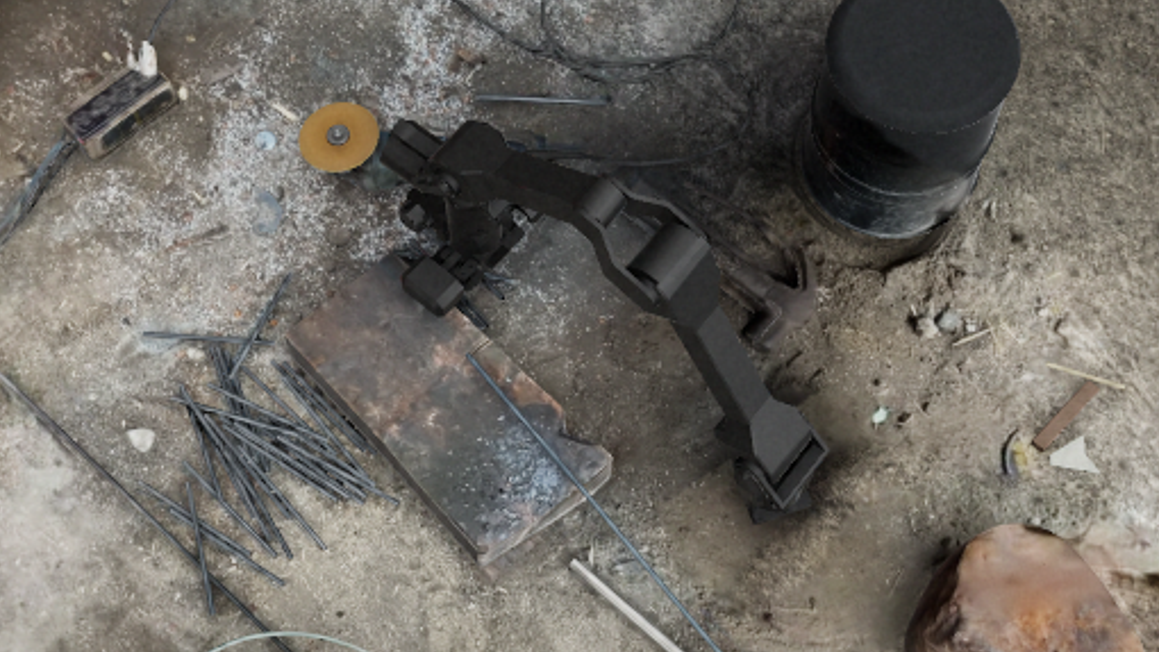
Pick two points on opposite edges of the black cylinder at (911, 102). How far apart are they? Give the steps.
Real size ≈ 18.9 cm
Opposite edges: (818, 79), (997, 123)
Size in pixels = sqrt((997 - 818)^2 + (123 - 79)^2) = 184 px
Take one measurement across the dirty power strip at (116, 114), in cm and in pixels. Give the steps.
Real size ≈ 13.2 cm
Opposite edges: (79, 149), (161, 72)
Size in pixels = sqrt((161 - 79)^2 + (149 - 72)^2) = 112 px
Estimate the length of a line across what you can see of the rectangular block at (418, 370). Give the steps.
Real size ≈ 34.6 cm
Opposite edges: (345, 288), (554, 521)
Size in pixels = sqrt((554 - 345)^2 + (521 - 288)^2) = 313 px
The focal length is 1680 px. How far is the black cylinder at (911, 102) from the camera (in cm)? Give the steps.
Distance = focal length * real size / size in pixels = 1680 * 18.9 / 184 = 172.6 cm
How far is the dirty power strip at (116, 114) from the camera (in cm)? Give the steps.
Distance = focal length * real size / size in pixels = 1680 * 13.2 / 112 = 198.0 cm
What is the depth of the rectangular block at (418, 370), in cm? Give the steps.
Distance = focal length * real size / size in pixels = 1680 * 34.6 / 313 = 185.7 cm
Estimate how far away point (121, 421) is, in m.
1.863
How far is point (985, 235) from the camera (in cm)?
193.3
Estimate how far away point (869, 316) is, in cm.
189.3
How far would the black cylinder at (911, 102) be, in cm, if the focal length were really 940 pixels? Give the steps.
Distance = focal length * real size / size in pixels = 940 * 18.9 / 184 = 96.6 cm
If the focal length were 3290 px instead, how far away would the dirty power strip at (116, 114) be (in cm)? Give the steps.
Distance = focal length * real size / size in pixels = 3290 * 13.2 / 112 = 387.8 cm
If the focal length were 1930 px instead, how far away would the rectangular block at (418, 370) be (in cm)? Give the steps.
Distance = focal length * real size / size in pixels = 1930 * 34.6 / 313 = 213.3 cm
